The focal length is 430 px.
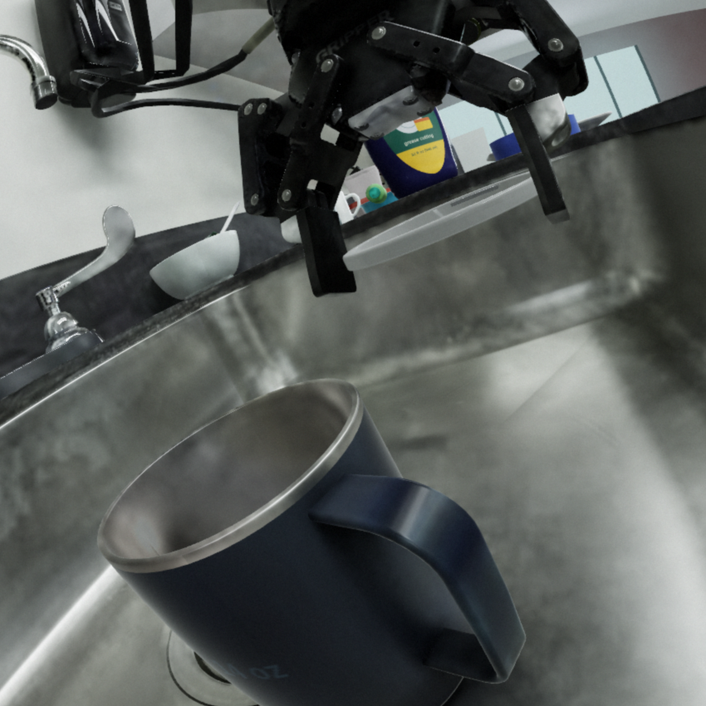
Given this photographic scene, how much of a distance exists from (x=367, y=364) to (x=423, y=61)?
30.7cm

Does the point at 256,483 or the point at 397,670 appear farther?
the point at 256,483

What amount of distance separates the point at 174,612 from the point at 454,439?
0.672ft

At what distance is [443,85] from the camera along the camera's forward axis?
137 millimetres

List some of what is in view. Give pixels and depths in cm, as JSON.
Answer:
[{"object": "faucet spout", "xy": [38, 82], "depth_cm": 21.5}, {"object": "faucet handle", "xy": [118, 219], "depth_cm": 32.9}]

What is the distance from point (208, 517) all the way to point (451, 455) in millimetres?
147

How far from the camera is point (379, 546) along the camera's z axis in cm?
9.4

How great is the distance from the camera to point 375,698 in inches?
3.59

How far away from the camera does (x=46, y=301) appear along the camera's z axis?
0.292 metres

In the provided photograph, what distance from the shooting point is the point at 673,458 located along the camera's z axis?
147 mm

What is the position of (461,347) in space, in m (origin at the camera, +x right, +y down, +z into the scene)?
(0.095, -0.004, 0.366)

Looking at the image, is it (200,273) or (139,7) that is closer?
(139,7)

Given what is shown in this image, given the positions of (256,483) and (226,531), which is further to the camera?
(256,483)

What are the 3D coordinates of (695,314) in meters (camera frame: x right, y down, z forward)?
(0.223, -0.023, 0.213)

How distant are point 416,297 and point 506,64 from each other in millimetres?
267

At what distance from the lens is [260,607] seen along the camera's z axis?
0.079 meters

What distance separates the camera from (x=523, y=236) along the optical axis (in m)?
0.324

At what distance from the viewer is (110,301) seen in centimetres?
42.1
